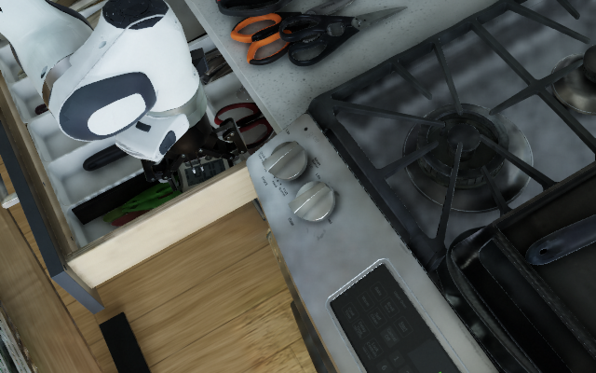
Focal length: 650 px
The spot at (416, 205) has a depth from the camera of 33.7 inches.
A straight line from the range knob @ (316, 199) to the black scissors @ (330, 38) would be 10.9 inches long.
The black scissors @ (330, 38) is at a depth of 37.2 inches.
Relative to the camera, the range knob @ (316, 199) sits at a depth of 31.2 inches.
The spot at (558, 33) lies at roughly 38.4 inches from the camera.
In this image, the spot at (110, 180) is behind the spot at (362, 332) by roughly 12.1 inches.
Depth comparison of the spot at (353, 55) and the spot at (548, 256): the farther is the spot at (353, 55).
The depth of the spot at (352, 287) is 30.3 inches.
